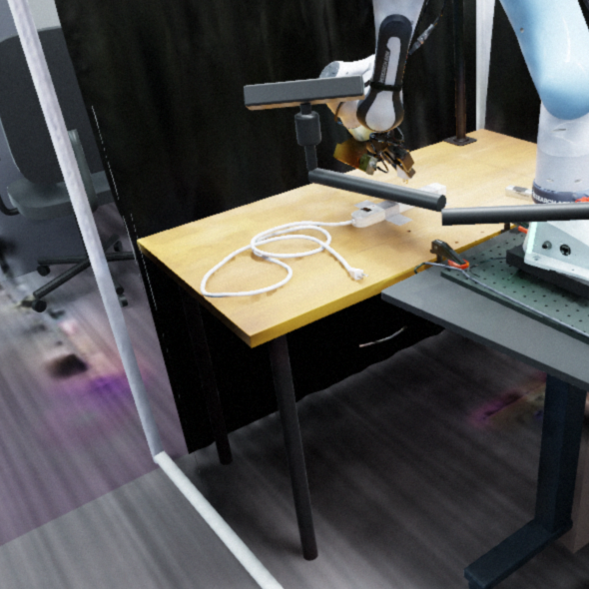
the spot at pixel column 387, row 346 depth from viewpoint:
8.3 feet
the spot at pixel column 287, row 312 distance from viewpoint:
4.7 feet
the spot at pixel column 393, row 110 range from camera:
4.9 feet
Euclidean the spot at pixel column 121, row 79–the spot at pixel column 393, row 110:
2.2 feet
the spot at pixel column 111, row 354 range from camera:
9.2 feet
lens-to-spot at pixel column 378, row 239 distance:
5.5 feet
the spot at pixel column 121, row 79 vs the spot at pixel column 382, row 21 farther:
the spot at pixel column 121, row 79
